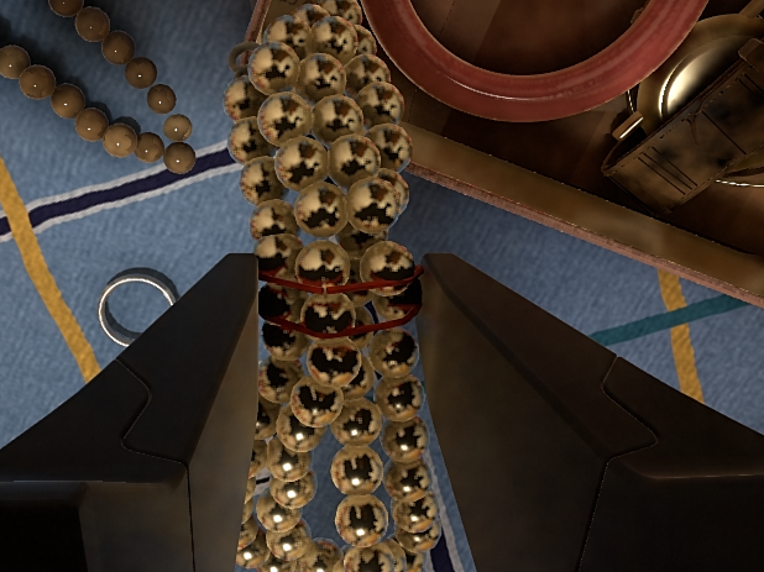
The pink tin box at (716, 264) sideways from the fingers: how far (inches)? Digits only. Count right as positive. 3.8
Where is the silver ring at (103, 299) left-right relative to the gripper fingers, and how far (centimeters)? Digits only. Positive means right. -5.3
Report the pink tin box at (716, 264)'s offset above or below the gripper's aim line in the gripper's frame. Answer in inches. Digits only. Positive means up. -1.4
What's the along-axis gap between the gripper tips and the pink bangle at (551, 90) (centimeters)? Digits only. 8.3
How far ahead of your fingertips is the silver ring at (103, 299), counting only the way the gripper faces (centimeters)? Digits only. 9.7
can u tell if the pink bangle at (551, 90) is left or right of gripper right
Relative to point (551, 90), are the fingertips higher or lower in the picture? lower
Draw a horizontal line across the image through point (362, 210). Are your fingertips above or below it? below
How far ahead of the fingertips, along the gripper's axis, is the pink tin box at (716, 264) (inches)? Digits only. 2.7
